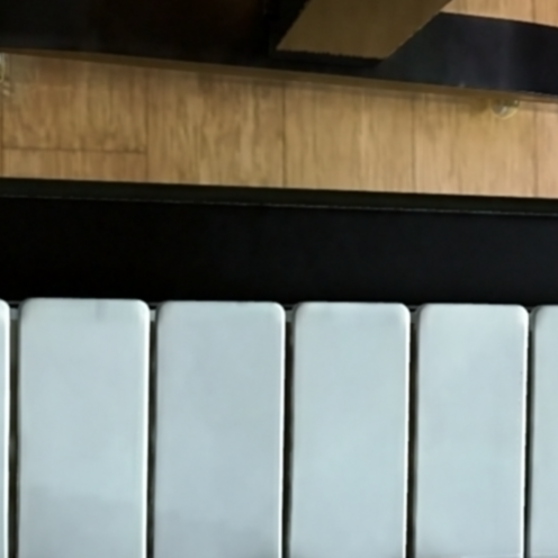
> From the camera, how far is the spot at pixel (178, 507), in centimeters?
16.2 centimeters, roughly.
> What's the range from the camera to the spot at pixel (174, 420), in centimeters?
It's about 16.3 centimeters away.
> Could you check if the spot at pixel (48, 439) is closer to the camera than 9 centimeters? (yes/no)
No
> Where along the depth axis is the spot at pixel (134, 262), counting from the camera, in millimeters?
Roughly 183 millimeters from the viewpoint.
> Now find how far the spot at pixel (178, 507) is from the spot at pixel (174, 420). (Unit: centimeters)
Approximately 1.6 centimeters.
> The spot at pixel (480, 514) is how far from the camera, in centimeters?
That's 17.4 centimeters.
